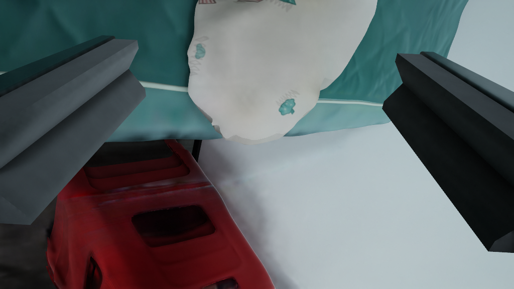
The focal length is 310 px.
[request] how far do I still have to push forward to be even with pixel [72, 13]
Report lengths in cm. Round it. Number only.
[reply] 4
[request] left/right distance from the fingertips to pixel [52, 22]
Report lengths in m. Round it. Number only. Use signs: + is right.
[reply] -0.10
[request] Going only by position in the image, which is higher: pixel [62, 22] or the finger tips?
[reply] pixel [62, 22]
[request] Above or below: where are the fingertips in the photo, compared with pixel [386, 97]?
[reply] above
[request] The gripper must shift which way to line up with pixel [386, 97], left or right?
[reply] right
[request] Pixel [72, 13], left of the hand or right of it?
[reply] left
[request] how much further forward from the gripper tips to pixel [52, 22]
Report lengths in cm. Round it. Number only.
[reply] 3
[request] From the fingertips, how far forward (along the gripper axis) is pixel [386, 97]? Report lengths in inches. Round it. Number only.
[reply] 10
